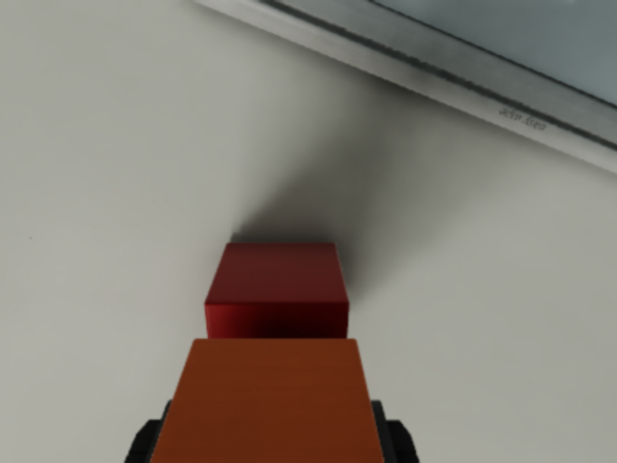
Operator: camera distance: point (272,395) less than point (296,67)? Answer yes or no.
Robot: Yes.
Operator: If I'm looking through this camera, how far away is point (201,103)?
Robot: 15.6 cm.
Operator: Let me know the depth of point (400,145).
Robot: 16.5 cm.
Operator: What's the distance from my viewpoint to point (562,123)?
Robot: 15.1 cm.
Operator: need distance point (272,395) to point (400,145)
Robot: 11.2 cm.
